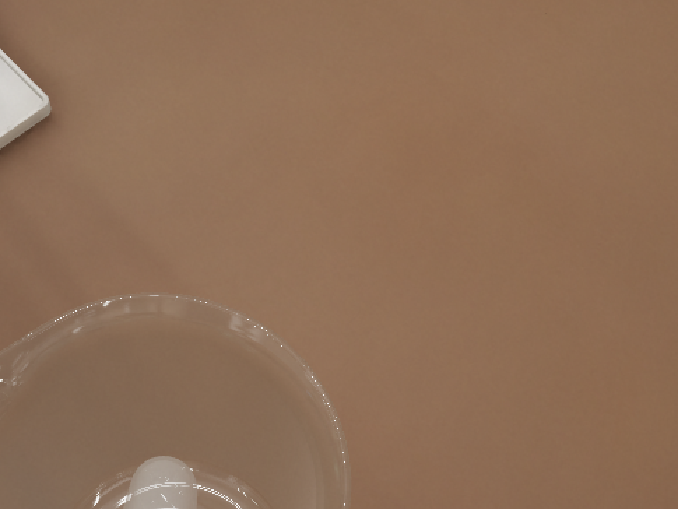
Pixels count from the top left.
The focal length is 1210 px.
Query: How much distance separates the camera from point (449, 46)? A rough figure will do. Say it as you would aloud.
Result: Sixteen inches
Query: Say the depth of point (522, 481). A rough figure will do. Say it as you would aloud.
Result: Thirteen inches
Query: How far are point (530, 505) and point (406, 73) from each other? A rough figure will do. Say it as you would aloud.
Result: Six inches
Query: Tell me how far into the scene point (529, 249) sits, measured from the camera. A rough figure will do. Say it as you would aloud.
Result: Fifteen inches
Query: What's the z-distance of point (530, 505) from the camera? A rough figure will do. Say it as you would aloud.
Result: Thirteen inches
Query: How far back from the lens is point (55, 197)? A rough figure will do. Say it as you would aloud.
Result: Fifteen inches
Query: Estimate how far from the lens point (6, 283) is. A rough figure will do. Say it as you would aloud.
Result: Fourteen inches
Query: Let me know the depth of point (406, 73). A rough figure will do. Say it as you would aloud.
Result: Sixteen inches
